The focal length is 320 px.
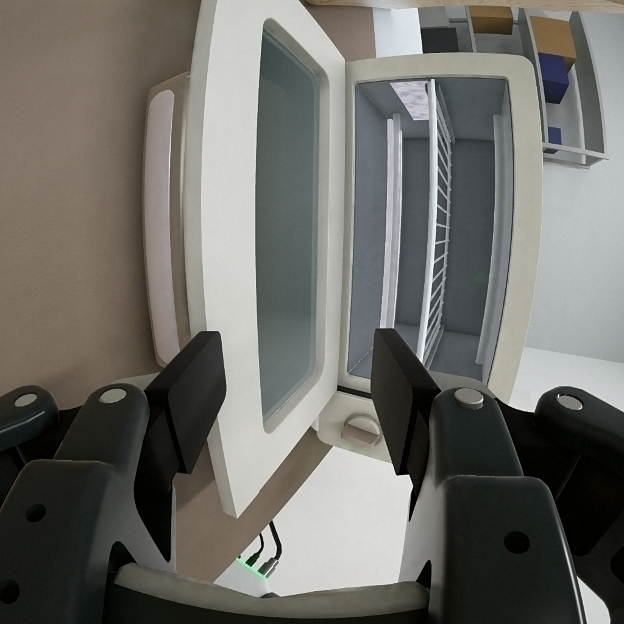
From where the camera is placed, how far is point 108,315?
0.118 meters

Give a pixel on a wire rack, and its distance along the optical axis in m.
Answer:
(426, 308), 0.248 m

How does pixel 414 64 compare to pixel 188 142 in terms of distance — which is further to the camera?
pixel 414 64

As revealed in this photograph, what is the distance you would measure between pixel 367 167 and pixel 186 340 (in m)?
0.233

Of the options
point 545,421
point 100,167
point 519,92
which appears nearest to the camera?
point 545,421

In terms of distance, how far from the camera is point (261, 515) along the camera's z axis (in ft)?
0.838

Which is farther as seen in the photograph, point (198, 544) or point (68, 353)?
point (198, 544)

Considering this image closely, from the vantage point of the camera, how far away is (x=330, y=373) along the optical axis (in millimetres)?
268

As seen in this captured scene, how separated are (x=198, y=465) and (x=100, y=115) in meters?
0.200

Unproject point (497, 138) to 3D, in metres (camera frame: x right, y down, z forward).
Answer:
(0.187, -0.176, 0.246)

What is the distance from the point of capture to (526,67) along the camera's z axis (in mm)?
151

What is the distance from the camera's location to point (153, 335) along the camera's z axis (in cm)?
13.4

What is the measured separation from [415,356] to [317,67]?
0.210m

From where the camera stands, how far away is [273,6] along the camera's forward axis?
0.362ft

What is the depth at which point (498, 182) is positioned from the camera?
0.259 m

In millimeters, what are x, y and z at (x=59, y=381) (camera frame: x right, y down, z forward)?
(-103, 29, 98)

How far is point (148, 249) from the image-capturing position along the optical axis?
0.394 feet

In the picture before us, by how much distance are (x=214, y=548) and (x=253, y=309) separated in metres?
0.205
